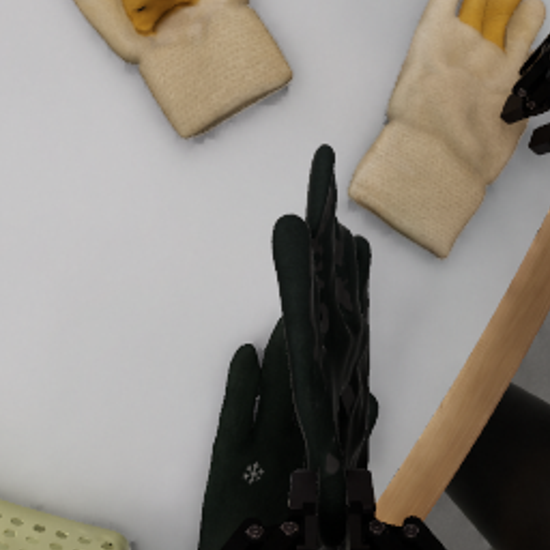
Q1. What is the depth value of point 198,162, in inches? Tell me briefly.
A1. 11.7 inches from the camera.

Q2. Could you estimate how far point 24,265 is from the camera, in inches? Tell me briefly.
A2. 11.4 inches.

Q3. Compute the depth of point 368,33 in camera coordinates. Give it in inches. Tell me briefly.
A3. 11.9 inches or so.

Q4. How far off is point 149,261 from whoever took this picture, in inches? Answer in a sentence.
A4. The camera is 11.8 inches from point 149,261.

Q5. Say which is more distant from the camera: point 134,273 or point 359,518. Answer in a sentence.
A5. Point 134,273 is deeper.

Q6. distance from camera to point 24,353, in inches? Answer in a sentence.
A6. The camera is 11.6 inches from point 24,353.

